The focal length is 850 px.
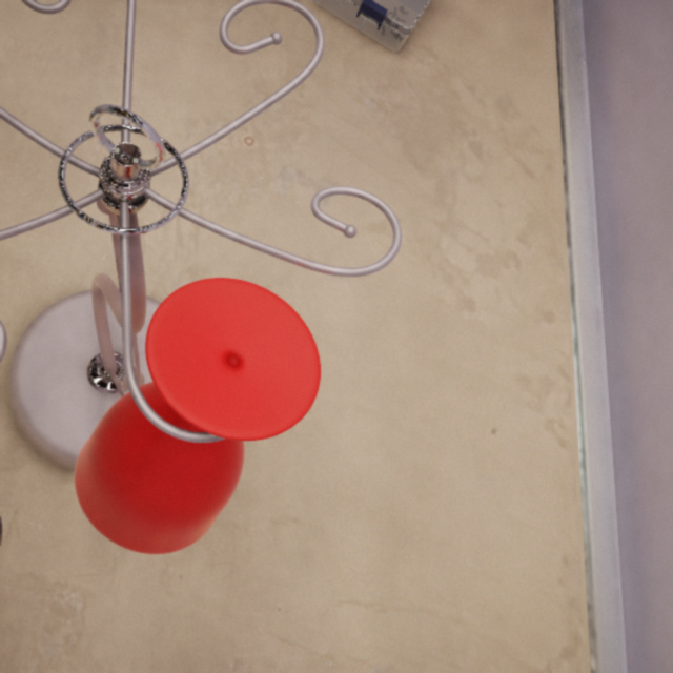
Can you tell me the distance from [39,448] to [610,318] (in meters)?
0.531

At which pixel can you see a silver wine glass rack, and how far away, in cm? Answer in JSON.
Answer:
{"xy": [101, 362], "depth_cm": 65.2}

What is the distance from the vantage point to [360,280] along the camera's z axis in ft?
2.515

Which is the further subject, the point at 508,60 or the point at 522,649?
the point at 508,60

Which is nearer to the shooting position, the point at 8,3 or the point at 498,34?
the point at 8,3

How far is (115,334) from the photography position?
66.8 cm

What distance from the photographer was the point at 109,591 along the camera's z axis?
627 mm

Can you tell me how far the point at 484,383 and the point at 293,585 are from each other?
0.246 metres

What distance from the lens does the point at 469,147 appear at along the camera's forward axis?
84.8cm

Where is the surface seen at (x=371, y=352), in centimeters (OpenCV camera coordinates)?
(3.1, 1.4, 74.5)

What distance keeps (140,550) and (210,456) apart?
9.3cm

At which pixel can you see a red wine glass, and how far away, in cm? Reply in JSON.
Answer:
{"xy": [243, 341], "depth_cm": 36.4}

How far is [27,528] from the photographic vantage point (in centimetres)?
62.7

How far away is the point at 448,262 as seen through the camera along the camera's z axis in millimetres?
797

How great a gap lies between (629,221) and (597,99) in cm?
17.1

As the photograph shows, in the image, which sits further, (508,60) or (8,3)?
(508,60)

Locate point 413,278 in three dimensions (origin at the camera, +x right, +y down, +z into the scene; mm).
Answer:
(71, -53, 781)

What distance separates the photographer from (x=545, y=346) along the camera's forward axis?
793mm

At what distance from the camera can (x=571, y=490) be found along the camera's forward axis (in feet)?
2.462
